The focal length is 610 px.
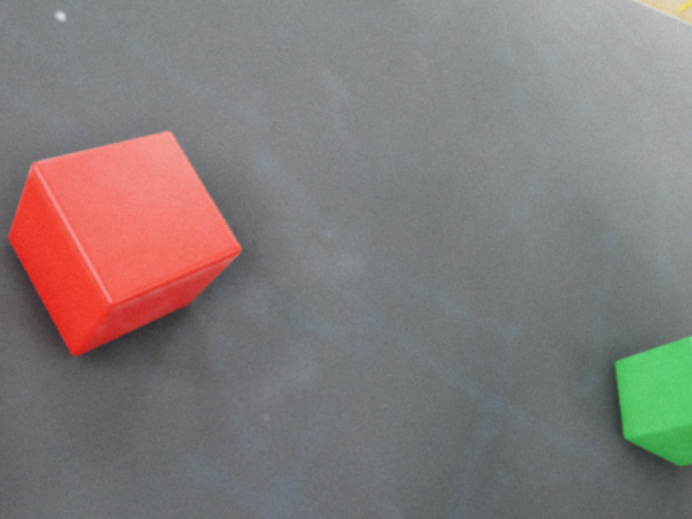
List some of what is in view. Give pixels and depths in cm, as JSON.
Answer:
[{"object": "green cube", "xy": [691, 388], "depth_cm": 20.3}, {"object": "red cube", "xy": [110, 261], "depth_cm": 10.4}]

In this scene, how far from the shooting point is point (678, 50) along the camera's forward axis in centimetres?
45.2

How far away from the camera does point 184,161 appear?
0.12 m

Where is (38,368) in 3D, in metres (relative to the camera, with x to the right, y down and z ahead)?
(-0.061, 0.022, 0.118)

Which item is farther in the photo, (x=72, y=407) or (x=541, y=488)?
(x=541, y=488)

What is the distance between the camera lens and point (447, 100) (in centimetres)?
24.7

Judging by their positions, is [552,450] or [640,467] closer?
[552,450]

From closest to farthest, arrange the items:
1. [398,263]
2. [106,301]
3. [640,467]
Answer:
[106,301]
[398,263]
[640,467]

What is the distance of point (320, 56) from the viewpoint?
0.698ft

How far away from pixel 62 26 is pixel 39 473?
112 millimetres

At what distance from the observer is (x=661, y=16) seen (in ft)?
1.54

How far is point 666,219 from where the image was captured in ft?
1.03

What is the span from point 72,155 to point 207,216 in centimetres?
2.7

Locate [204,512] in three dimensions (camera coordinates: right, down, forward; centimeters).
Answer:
(-2.9, 5.2, 12.4)

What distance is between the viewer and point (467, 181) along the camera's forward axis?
230 mm

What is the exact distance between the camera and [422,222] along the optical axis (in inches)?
8.06

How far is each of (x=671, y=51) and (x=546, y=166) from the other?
24.8 centimetres

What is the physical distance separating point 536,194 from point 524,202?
1.1 cm
